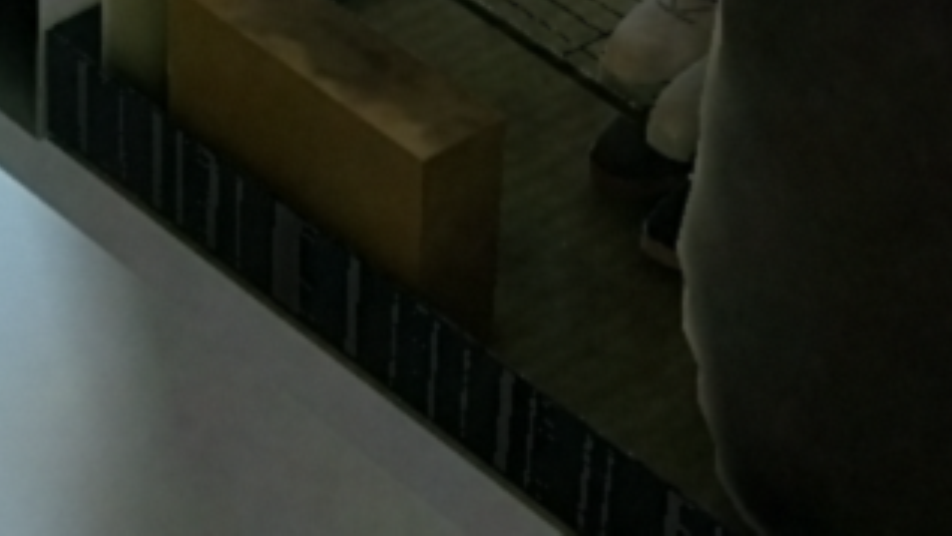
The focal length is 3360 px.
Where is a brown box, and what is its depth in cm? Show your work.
Pixel: (270, 49)
Edge pixels: (297, 209), (411, 53)
Size in the image = sqrt((411 - 297)**2 + (209 - 53)**2) = 193 px
Actual size ~ 14.5 cm
Distance from the camera = focal length * actual size / size in the image = 3360 * 14.5 / 193 = 252.4 cm
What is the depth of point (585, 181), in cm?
262.7
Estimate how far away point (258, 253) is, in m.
2.479
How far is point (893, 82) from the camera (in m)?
1.961
